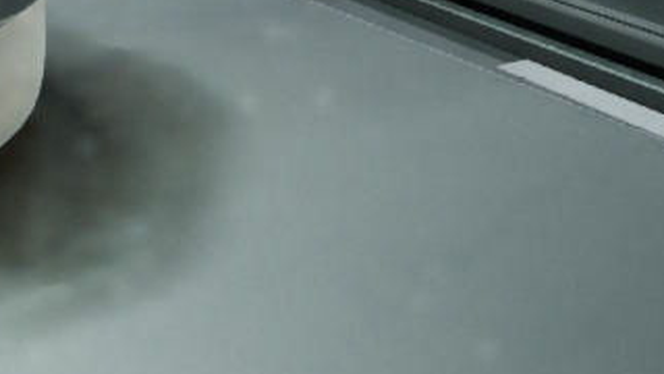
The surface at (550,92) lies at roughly 11 inches from the camera.
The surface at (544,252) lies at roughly 7 inches from the camera.
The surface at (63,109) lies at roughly 8 inches from the camera.
